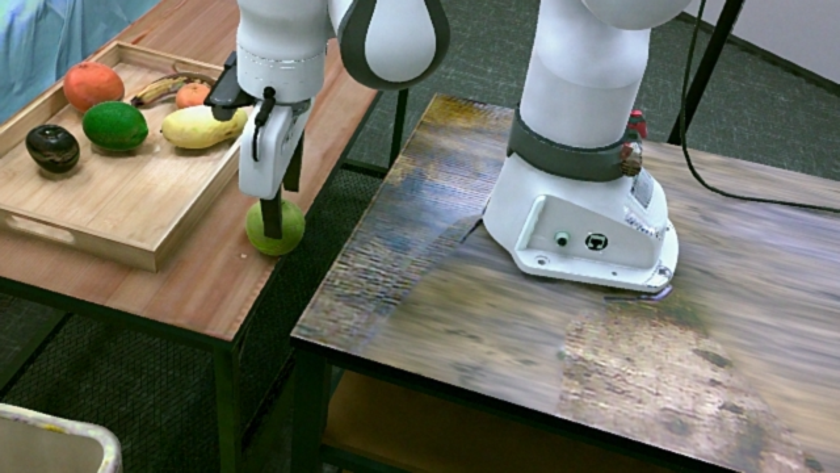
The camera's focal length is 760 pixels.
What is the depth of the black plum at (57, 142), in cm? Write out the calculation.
Physical span: about 5.6 cm
Endpoints: (36, 164), (69, 131)
Span in pixels = sqrt((69 - 36)^2 + (164 - 131)^2) = 47 px
Distance from the camera = focal length * physical span / span in pixels = 760 * 5.6 / 47 = 90.6 cm
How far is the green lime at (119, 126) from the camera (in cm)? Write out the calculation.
Physical span: about 8.1 cm
Endpoints: (83, 126), (146, 126)
Span in pixels = 146 - 83 = 63 px
Distance from the camera = focal length * physical span / span in pixels = 760 * 8.1 / 63 = 97.7 cm
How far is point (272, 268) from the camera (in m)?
0.908
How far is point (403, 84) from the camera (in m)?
0.683
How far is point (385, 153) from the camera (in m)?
1.966
